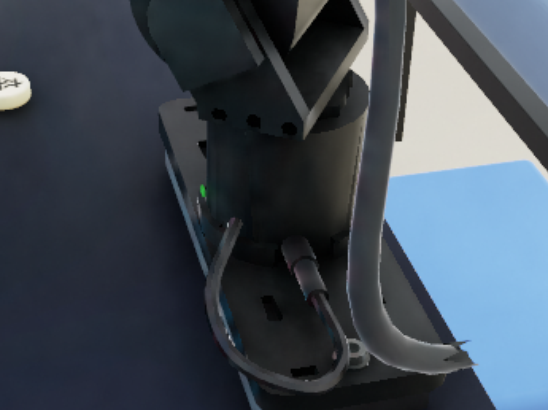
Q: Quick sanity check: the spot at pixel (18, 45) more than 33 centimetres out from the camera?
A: yes
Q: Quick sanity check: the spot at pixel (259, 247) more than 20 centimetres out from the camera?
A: yes
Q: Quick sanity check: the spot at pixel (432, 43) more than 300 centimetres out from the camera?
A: no
